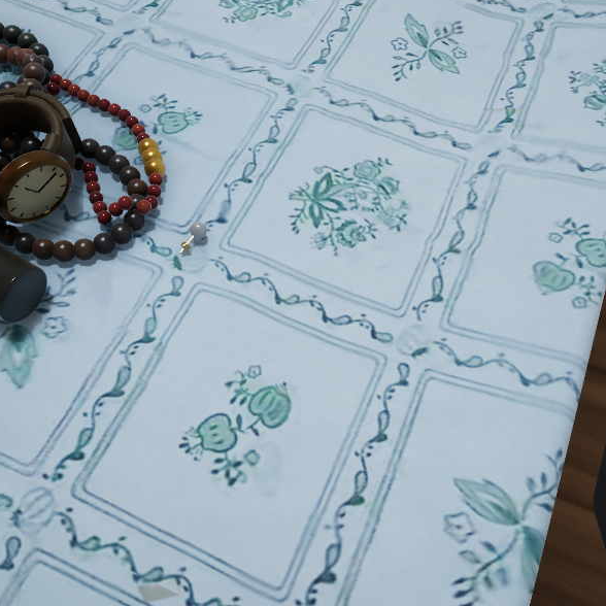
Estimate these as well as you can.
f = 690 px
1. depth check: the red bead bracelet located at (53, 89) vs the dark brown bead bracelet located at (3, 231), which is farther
The red bead bracelet.
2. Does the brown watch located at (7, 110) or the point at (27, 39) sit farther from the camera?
The point at (27, 39).
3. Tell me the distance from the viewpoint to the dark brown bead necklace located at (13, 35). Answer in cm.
30.1 centimeters.
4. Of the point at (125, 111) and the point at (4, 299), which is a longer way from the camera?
The point at (125, 111).
